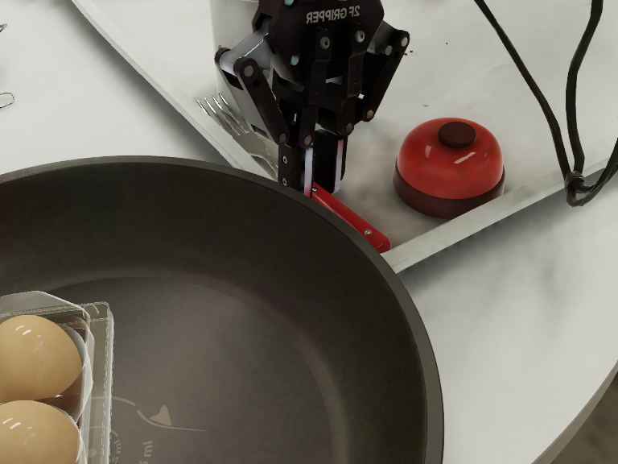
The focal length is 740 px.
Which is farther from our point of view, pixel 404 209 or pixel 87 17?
pixel 87 17

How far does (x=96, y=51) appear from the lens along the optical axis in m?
0.61

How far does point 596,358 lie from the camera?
38.6 centimetres

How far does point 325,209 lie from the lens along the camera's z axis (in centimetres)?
38.3

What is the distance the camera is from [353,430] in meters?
0.35

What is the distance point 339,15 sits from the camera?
0.41 meters

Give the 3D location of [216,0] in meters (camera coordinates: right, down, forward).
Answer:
(-0.060, -0.149, 0.476)

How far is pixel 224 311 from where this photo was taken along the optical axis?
15.91 inches

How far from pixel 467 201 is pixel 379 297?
0.12 m

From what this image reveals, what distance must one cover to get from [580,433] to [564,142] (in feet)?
2.62

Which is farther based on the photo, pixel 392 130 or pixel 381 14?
pixel 392 130

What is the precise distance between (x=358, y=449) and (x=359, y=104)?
0.21m

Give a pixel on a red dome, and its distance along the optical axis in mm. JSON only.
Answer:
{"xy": [444, 176], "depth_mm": 439}

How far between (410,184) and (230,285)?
0.420 ft

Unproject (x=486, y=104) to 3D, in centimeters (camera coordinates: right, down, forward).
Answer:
(13.1, -9.4, 54.4)

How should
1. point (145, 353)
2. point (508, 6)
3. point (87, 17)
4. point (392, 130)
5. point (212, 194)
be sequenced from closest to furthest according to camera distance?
1. point (145, 353)
2. point (212, 194)
3. point (392, 130)
4. point (87, 17)
5. point (508, 6)

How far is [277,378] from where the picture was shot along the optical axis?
0.37 meters

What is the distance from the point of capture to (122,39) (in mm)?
574
